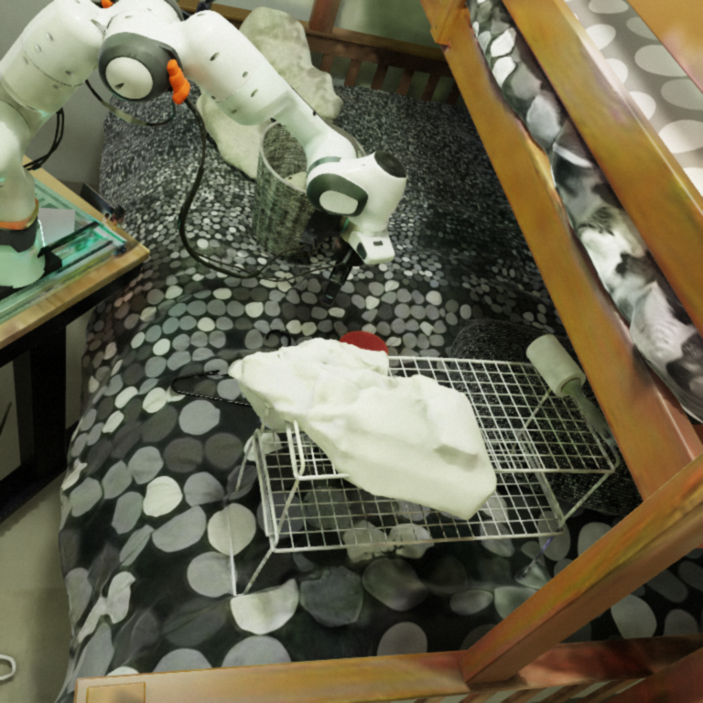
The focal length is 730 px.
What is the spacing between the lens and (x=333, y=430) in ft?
3.406

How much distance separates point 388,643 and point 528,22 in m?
1.033

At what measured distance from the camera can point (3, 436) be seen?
2170mm

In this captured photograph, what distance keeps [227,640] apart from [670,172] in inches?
37.29

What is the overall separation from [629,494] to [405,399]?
0.710 metres

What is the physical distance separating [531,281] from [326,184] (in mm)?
998

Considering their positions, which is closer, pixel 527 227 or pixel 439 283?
pixel 527 227

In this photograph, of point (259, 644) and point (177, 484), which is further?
point (177, 484)

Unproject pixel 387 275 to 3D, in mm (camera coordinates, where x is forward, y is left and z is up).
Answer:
(1914, -95, 199)

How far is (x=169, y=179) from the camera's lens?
1.965m

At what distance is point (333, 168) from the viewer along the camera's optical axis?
129.1cm

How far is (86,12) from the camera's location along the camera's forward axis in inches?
43.01

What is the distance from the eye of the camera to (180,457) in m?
1.417

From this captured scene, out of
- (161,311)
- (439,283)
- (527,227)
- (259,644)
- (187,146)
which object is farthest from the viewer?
(187,146)

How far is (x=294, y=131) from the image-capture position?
1337mm

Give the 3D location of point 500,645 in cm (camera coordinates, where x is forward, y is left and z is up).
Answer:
(103.2, -21.2, -41.9)

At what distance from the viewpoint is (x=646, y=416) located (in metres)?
0.815
